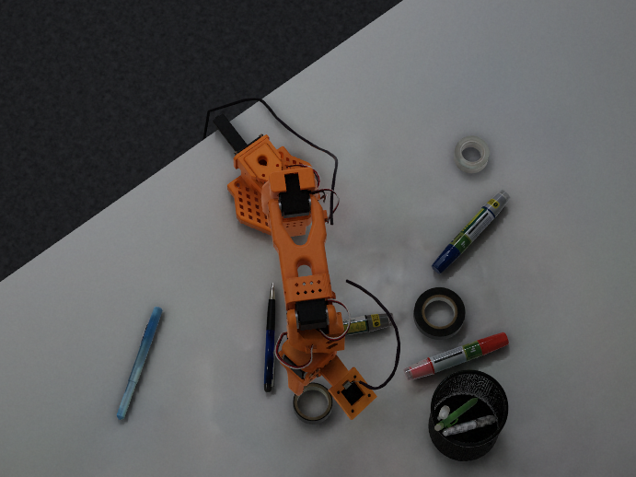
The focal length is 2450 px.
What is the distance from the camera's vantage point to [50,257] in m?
2.979

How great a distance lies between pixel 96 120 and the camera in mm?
3805

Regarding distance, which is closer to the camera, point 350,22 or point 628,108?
point 628,108

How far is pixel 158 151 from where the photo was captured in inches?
149.31

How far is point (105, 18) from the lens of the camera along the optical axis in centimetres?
385.5

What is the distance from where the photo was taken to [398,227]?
3000mm

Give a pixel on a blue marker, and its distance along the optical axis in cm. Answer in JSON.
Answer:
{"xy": [487, 209], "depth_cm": 298.7}

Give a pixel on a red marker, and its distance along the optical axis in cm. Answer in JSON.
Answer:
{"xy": [463, 354], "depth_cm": 293.4}

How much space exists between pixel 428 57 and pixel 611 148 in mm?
254

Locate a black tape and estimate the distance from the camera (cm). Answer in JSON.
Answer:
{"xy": [438, 334], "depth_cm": 294.4}

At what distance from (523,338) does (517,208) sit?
16.4cm

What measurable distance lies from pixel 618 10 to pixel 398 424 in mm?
602

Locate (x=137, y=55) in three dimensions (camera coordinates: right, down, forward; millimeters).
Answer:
(-283, -286, 3838)

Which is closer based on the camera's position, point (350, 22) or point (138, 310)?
point (138, 310)

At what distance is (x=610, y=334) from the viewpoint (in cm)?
296.6

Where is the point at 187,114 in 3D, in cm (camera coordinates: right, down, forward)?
(-20.3, -19.3, 381.1)

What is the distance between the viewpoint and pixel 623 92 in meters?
3.058

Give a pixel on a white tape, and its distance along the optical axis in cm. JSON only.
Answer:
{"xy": [461, 163], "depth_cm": 300.5}

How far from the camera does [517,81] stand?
10.036ft

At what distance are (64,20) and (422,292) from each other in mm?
1100

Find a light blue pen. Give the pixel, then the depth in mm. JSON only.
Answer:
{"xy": [141, 359], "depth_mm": 2932}
